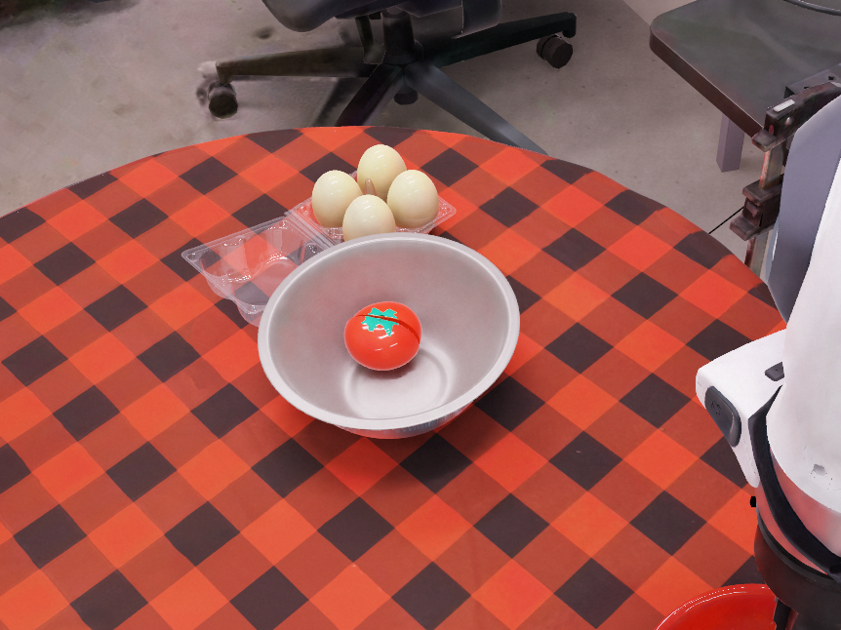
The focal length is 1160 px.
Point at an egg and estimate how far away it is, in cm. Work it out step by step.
Position in the image: (410, 189)
Edges: (402, 172), (422, 226)
Apparent size = √((422 − 402)² + (226 − 172)²) = 58 px
Real size ≈ 4.9 cm
Distance from the camera = focal length × real size / apparent size = 1160 × 4.9 / 58 = 98.0 cm
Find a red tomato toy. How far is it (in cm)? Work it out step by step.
Position in the image: (377, 348)
Edges: (344, 335), (415, 354)
Apparent size = √((415 − 344)² + (354 − 335)²) = 73 px
Real size ≈ 5.8 cm
Distance from the camera = focal length × real size / apparent size = 1160 × 5.8 / 73 = 92.2 cm
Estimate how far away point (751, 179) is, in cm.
216.8
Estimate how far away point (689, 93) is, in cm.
233.9
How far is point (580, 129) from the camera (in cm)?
228.4
